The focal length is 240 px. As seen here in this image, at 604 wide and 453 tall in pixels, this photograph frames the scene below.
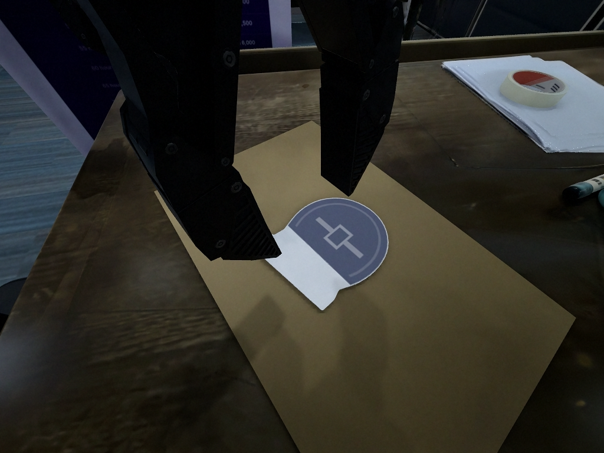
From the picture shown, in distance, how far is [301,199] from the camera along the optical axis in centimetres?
28.4

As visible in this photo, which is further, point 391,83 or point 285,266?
point 285,266

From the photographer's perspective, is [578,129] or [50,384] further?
[578,129]

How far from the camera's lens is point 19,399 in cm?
17.5

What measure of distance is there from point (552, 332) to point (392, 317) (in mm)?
140

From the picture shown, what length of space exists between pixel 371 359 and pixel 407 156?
10.79 inches

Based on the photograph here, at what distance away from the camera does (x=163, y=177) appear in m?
0.063

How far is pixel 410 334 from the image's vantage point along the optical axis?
201mm

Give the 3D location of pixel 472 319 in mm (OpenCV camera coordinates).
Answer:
(152, 83, 209)

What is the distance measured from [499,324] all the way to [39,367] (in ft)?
1.265

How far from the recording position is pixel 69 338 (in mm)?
199

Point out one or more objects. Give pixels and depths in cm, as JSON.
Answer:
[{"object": "round sticker", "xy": [345, 256], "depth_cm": 23.7}, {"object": "masking tape roll", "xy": [558, 87], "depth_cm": 41.7}]

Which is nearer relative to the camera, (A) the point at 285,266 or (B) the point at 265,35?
(A) the point at 285,266

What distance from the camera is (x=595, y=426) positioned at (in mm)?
172

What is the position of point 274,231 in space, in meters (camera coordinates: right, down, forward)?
(-0.030, 0.005, 0.258)

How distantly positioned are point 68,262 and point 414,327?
0.341 meters

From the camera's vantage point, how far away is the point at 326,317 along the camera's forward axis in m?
0.208

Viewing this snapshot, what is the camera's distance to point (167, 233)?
0.260m
